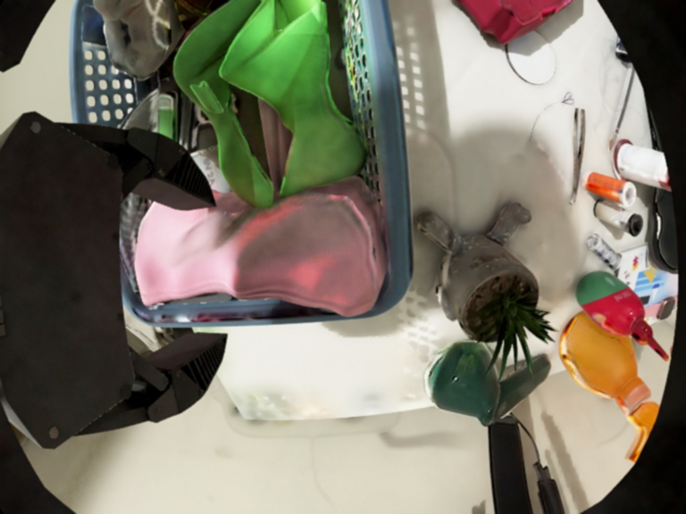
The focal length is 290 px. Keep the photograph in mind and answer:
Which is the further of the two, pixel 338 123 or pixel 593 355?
pixel 593 355

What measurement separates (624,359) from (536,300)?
0.150 metres

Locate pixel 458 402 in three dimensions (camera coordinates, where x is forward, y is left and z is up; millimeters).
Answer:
(230, -105, -132)

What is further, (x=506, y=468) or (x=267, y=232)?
(x=506, y=468)

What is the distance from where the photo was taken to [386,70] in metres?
0.121

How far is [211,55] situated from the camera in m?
0.125

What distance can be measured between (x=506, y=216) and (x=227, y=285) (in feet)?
0.689

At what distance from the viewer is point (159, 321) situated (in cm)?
18.9

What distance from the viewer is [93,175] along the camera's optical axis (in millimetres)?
60

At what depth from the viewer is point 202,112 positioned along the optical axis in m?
0.184

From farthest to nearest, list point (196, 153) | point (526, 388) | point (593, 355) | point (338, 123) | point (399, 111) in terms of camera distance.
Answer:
point (526, 388) → point (593, 355) → point (196, 153) → point (338, 123) → point (399, 111)

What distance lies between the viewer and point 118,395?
2.45 inches

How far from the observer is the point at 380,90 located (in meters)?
0.125

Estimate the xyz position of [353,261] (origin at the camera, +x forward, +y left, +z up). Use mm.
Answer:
(153, -5, -2)

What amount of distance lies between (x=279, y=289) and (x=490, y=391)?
0.214 metres

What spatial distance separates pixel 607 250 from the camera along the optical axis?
0.210 meters

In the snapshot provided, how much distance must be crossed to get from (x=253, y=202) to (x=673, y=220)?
0.396m
